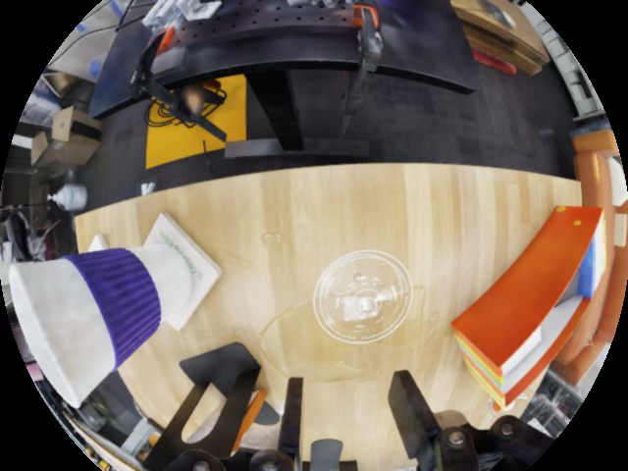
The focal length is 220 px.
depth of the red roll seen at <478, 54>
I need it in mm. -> 711
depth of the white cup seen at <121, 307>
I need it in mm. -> 91
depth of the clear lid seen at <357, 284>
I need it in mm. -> 183
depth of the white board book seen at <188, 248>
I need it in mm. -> 189
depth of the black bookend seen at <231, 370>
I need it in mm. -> 215
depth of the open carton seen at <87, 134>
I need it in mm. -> 730
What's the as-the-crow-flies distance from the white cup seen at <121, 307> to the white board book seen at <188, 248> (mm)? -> 103
